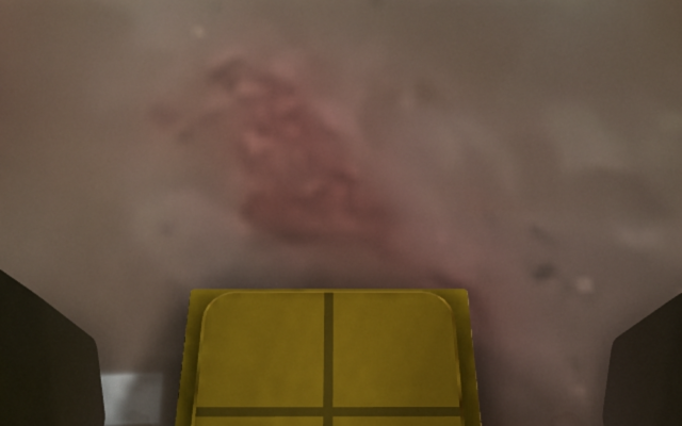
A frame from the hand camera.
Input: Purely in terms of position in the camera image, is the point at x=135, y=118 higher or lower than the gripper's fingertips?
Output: The point at x=135, y=118 is higher in the camera image.
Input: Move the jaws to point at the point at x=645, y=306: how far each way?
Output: Slide 0.041 m right and 0.001 m up.
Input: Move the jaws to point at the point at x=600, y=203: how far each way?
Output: Slide 0.038 m right and 0.012 m up.
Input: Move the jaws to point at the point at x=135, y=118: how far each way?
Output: Slide 0.035 m left and 0.022 m up.
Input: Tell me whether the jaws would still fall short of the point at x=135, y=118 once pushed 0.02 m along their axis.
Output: yes
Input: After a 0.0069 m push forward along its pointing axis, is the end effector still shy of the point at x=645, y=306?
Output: yes
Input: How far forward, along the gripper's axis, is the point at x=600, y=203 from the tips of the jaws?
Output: Approximately 0.031 m.
